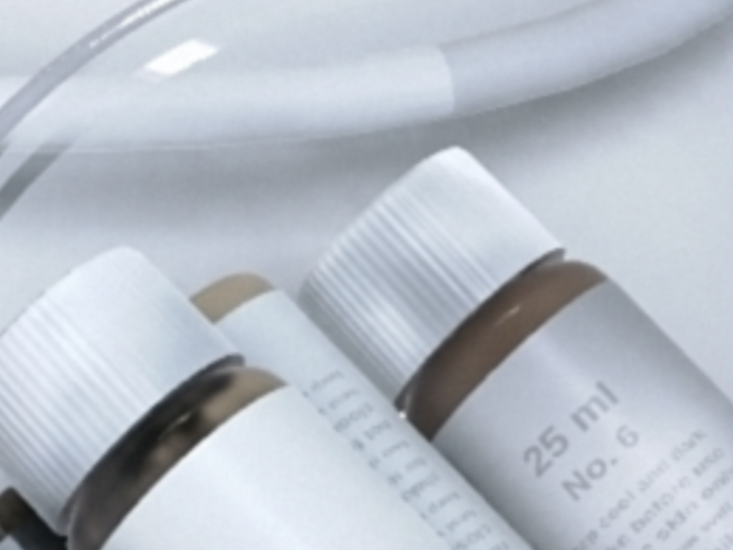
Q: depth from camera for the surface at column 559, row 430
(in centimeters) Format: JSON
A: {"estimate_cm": 36.4}
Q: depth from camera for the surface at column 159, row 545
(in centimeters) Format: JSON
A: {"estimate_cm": 33.8}
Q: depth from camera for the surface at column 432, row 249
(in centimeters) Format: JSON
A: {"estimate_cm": 36.9}
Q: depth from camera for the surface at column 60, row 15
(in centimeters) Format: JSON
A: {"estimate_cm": 42.5}
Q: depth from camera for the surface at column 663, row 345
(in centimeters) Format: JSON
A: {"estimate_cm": 37.0}
